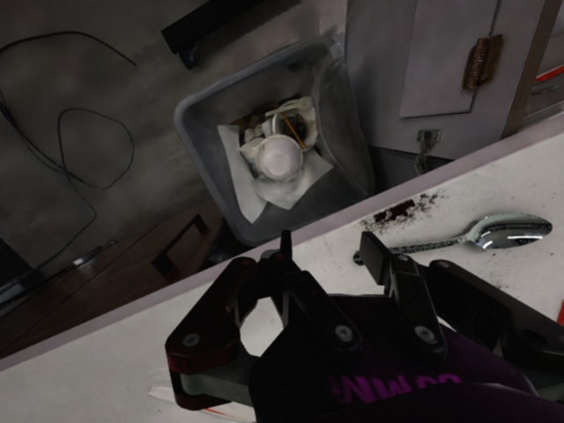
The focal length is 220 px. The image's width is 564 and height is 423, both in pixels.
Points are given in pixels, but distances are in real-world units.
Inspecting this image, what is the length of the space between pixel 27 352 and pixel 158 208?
877 mm

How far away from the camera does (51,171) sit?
1.060 metres

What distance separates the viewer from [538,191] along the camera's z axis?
232 mm

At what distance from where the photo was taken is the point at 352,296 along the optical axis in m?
0.095

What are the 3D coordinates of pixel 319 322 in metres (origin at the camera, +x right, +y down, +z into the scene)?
(0.013, 0.037, 0.074)

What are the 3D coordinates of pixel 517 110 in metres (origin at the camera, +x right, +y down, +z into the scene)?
(0.261, -0.112, 0.243)

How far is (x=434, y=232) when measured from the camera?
246 millimetres

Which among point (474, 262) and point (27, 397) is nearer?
point (474, 262)

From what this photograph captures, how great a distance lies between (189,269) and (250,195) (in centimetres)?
33.1

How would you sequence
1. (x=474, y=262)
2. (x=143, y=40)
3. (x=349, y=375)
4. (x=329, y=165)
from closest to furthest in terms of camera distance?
(x=349, y=375), (x=474, y=262), (x=329, y=165), (x=143, y=40)

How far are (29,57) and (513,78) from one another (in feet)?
4.994

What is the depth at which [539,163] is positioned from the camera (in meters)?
0.221

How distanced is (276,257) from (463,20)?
411mm

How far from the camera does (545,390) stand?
0.067 metres

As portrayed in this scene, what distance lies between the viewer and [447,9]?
0.318 meters

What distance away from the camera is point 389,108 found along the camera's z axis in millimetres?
495

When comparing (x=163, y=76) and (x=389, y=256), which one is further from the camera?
(x=163, y=76)
